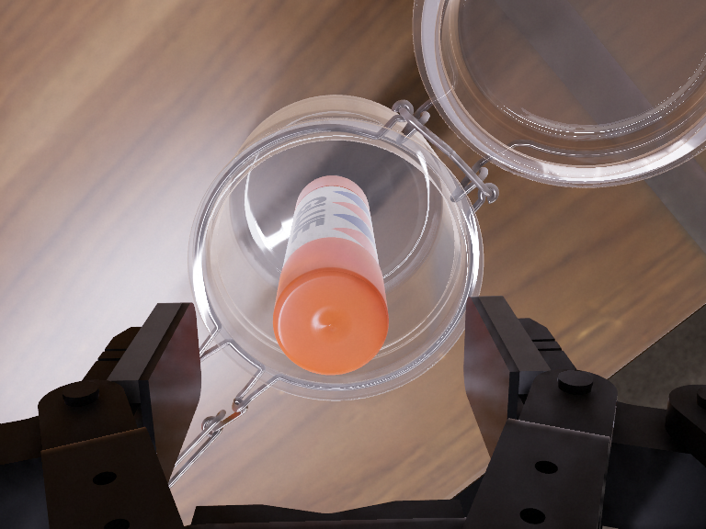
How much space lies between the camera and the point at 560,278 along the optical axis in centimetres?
28.2

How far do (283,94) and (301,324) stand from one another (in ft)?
0.382

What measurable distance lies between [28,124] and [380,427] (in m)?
0.176

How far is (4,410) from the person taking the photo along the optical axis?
295 mm

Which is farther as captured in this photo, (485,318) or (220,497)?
(220,497)

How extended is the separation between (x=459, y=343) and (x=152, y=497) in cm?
22.2

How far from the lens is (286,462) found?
1.003 ft

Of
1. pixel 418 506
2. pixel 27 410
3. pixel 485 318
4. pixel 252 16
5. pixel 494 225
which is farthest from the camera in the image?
pixel 27 410

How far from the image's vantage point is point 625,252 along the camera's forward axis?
0.279 metres

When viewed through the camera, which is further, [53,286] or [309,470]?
[309,470]

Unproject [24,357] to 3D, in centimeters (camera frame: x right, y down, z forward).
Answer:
(-12.8, 3.6, 28.8)

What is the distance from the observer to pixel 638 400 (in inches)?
50.64

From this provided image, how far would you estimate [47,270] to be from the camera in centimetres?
27.7

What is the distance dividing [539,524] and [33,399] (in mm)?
267

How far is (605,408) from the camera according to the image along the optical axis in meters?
0.103

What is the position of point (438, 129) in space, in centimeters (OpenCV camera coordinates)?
(3.0, -4.8, 26.3)

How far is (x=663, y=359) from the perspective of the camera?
126.2cm
